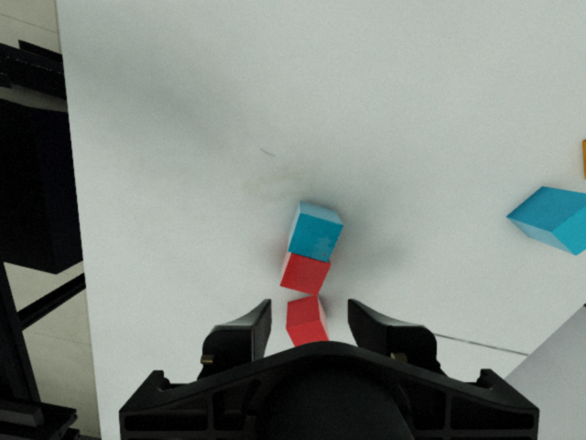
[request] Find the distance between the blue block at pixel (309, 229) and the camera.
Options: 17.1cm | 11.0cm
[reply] 17.1cm
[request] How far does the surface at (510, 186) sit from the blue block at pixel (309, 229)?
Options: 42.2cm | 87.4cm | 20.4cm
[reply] 20.4cm
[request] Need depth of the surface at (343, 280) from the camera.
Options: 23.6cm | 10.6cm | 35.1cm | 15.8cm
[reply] 23.6cm
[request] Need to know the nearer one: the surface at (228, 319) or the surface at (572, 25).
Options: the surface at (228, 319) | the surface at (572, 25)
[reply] the surface at (572, 25)
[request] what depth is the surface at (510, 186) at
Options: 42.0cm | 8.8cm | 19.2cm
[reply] 19.2cm
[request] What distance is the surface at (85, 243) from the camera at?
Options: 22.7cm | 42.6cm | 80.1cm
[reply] 22.7cm
